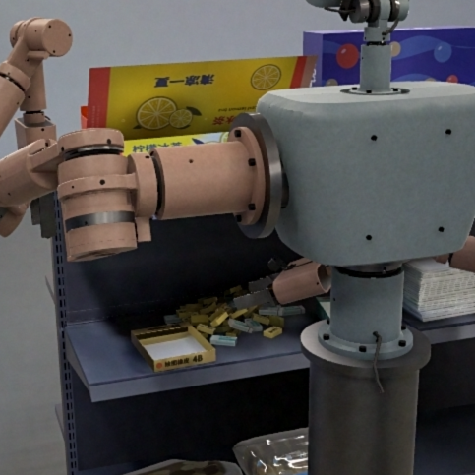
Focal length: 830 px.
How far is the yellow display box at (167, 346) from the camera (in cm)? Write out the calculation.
Actual size ≈ 13.8 cm
Edge pixels: (139, 352), (207, 340)
Size in the image = √((207 − 139)² + (352 − 340)²) = 69 px
Depth = focal length × actual size ÷ size in the image = 830 × 13.8 ÷ 69 = 166.0 cm
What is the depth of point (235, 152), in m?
1.06
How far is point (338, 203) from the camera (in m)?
1.04
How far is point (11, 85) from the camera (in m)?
1.31
